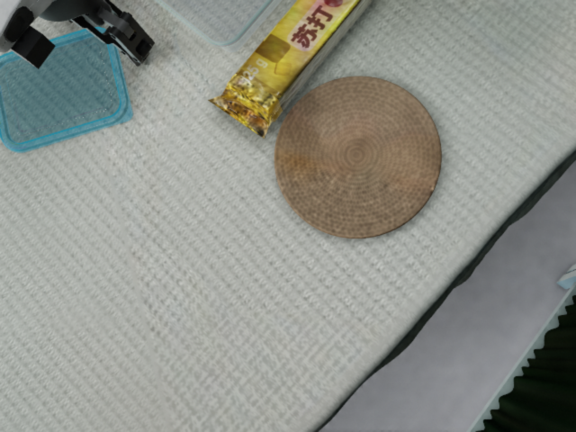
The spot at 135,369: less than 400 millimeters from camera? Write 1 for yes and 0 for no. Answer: 0
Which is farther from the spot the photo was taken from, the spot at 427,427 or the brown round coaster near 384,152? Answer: spot at 427,427
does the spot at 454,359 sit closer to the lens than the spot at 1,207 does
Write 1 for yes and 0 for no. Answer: 0
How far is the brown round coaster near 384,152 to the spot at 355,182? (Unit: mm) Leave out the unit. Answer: 41
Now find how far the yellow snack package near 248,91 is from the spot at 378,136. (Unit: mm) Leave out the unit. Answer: 134
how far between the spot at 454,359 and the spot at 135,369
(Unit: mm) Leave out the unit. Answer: 811
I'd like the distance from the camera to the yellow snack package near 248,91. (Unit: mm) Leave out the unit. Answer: 707
